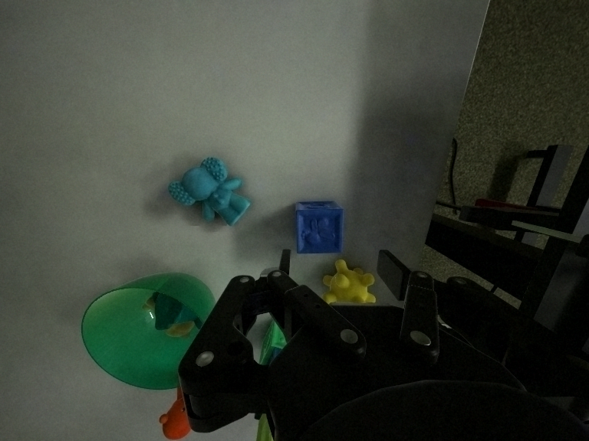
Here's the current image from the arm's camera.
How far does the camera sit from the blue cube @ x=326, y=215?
Looks like 22.2 centimetres.
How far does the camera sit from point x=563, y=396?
Looks like 6.3 centimetres.
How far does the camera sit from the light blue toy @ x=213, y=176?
Looks like 23.3 centimetres.
